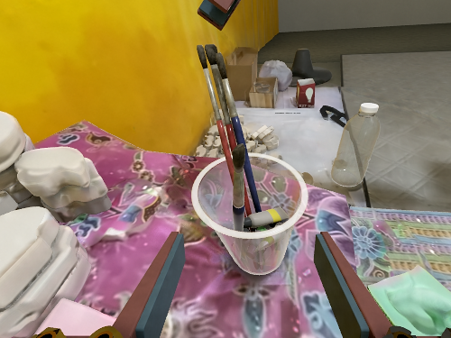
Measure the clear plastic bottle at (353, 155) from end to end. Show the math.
Actual size ≈ 20.7 cm
Endpoints: (343, 186), (367, 114)
Size in pixels = √((367 − 343)² + (186 − 114)²) = 76 px
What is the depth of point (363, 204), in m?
0.64
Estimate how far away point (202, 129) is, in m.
0.97
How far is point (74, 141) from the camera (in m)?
0.34
